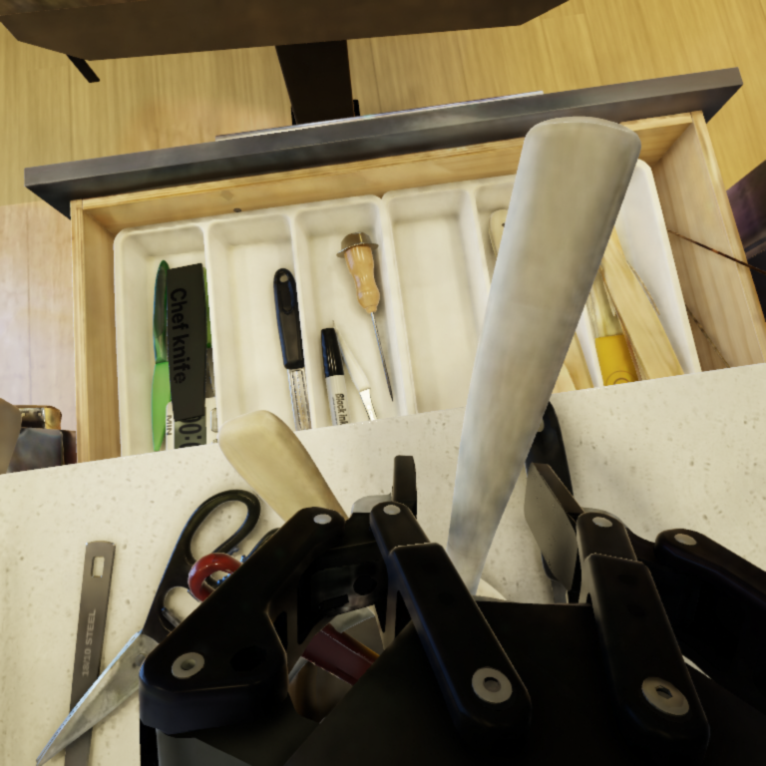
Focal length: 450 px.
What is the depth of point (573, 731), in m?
0.066
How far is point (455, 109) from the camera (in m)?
0.410
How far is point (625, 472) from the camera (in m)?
0.313
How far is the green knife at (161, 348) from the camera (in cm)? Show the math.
Actual size ≈ 20.2 cm
Endpoints: (161, 260), (161, 442)
Apparent size = 442 − 260 = 182 px
Distance = focal length × actual size / apparent size = 450 × 20.2 / 182 = 49.9 cm
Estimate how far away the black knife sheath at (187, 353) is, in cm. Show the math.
Actual size ≈ 17.1 cm
Endpoints: (185, 266), (189, 418)
Apparent size = √((189 − 185)² + (418 − 266)²) = 152 px
Distance = focal length × actual size / apparent size = 450 × 17.1 / 152 = 50.6 cm
